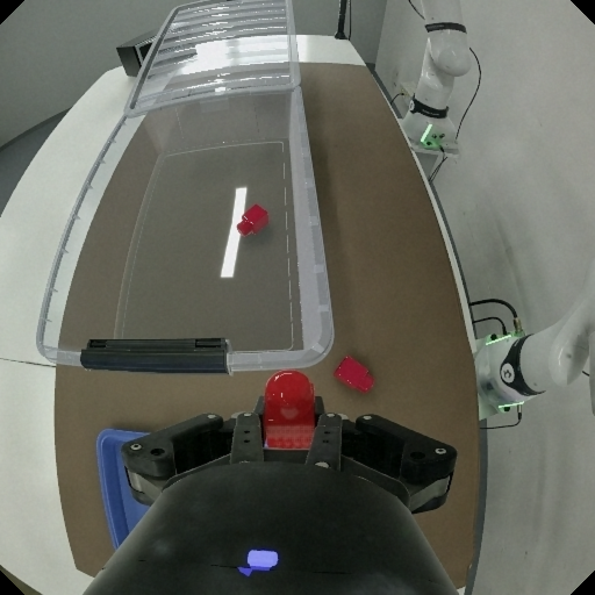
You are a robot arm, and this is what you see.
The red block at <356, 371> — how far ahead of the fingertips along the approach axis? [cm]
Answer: 20.5 cm
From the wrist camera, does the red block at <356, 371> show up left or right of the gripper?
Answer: right
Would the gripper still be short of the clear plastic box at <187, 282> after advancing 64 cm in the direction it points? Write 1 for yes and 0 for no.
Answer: 0
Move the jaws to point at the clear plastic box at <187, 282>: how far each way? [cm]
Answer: left: 18.9 cm, then up: 11.4 cm
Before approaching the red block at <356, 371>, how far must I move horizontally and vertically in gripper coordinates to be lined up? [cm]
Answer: right: 8.9 cm, then down: 2.0 cm
